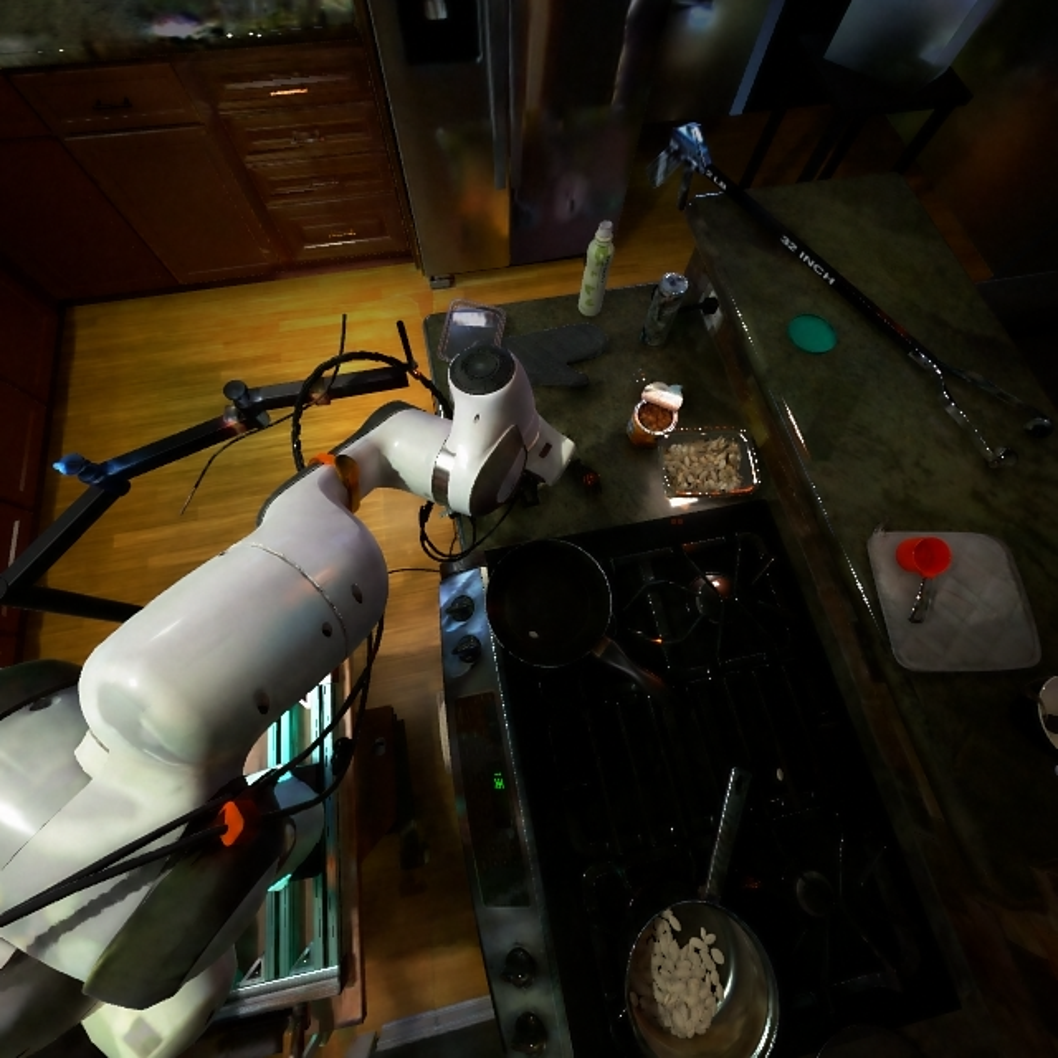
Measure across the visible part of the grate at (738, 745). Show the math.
Physical span ≈ 45.4 cm
Edge pixels: (558, 789), (841, 721)
Span in pixels = √((841 - 558)² + (789 - 721)²) = 291 px
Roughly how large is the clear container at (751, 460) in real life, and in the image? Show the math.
Physical span ≈ 18.7 cm
Edge pixels: (659, 464), (756, 460)
Span in pixels = √((756 - 659)² + (464 - 460)²) = 97 px
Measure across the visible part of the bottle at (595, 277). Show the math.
Physical span ≈ 16.8 cm
Edge pixels: (589, 315), (602, 238)
Span in pixels = √((602 - 589)² + (315 - 238)²) = 78 px
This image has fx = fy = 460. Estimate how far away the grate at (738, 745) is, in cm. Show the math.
Depth = focal length · physical span / span in pixels = 460 · 45.4 / 291 = 71.8 cm
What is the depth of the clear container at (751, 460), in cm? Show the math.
Depth = focal length · physical span / span in pixels = 460 · 18.7 / 97 = 88.7 cm
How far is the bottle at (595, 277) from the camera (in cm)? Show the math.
Depth = focal length · physical span / span in pixels = 460 · 16.8 / 78 = 99.1 cm
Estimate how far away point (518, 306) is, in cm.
104.0
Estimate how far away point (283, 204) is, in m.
1.804
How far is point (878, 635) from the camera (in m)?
0.666
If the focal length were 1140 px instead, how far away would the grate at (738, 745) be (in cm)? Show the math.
Depth = focal length · physical span / span in pixels = 1140 · 45.4 / 291 = 177.9 cm
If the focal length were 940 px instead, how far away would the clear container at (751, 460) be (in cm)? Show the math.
Depth = focal length · physical span / span in pixels = 940 · 18.7 / 97 = 181.2 cm
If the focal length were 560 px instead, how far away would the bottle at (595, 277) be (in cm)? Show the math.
Depth = focal length · physical span / span in pixels = 560 · 16.8 / 78 = 120.6 cm
